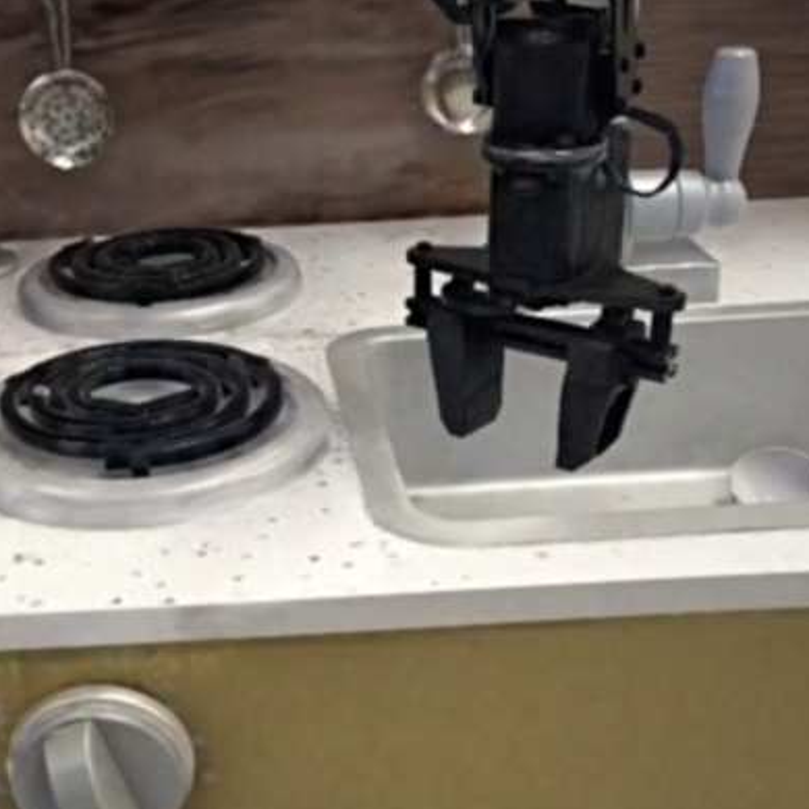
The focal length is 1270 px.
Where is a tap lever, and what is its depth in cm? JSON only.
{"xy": [720, 135], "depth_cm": 53.4}
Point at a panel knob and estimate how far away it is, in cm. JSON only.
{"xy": [63, 774], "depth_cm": 34.7}
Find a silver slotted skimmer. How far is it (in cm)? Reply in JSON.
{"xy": [86, 156], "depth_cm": 62.3}
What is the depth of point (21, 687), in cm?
36.5
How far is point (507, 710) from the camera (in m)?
0.370
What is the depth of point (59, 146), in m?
0.622
